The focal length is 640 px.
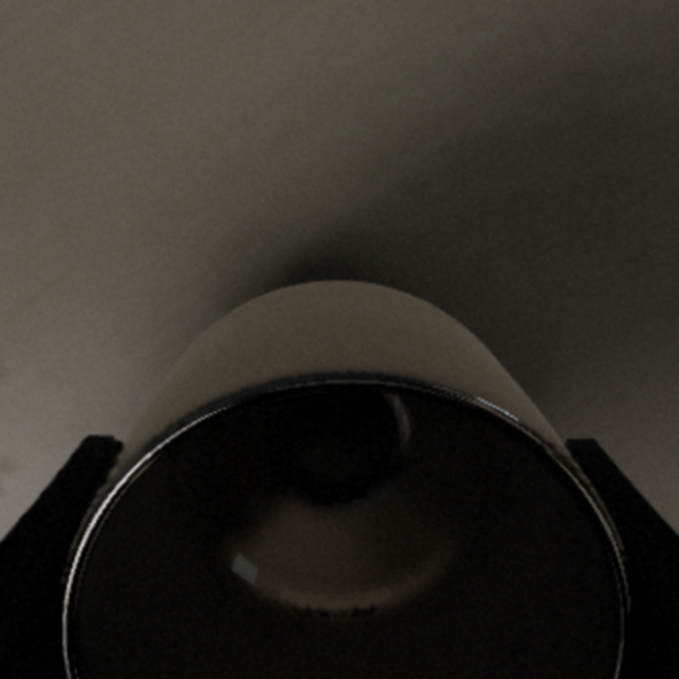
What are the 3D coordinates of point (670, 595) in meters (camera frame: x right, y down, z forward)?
(0.040, 0.032, 0.079)

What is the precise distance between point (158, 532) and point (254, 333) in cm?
5.2

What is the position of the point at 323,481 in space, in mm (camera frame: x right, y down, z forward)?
(-4, 33, 147)

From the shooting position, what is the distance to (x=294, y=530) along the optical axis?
14.4 cm

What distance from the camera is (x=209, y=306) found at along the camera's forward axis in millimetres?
145

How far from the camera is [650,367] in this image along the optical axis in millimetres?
151

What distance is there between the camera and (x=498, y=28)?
5.31 inches

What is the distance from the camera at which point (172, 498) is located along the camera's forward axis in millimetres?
127

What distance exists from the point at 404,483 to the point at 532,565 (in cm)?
4.2

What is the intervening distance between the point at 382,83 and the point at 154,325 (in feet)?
0.241

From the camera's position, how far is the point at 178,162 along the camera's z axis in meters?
0.138

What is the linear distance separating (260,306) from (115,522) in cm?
4.0

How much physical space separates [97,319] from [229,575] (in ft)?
0.211

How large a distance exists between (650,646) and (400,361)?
4.8 centimetres

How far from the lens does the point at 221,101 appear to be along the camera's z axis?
0.446ft

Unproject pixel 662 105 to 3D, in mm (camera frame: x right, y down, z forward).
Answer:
(69, -50, 139)

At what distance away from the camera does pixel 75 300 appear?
14.3 cm

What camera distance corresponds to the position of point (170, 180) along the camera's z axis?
0.139 meters
